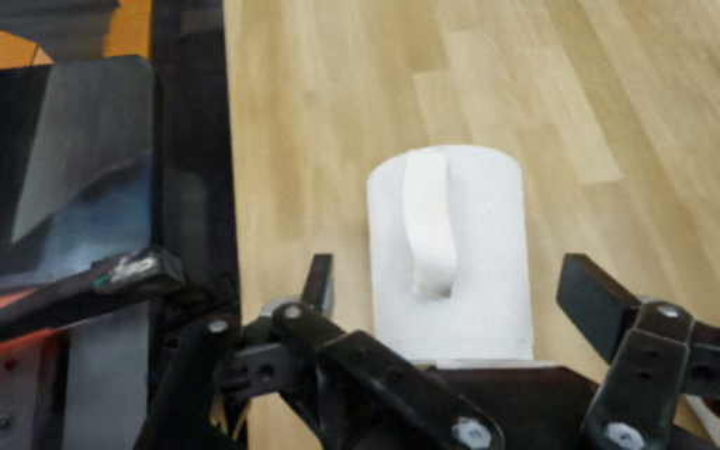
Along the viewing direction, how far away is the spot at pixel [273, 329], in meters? 0.110 meters.
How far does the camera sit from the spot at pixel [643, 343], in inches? 3.6 inches.
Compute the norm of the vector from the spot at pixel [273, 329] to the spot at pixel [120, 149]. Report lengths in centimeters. 19.8 centimeters.
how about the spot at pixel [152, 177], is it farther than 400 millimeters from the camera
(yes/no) No.
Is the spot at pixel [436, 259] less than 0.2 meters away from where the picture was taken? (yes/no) Yes.
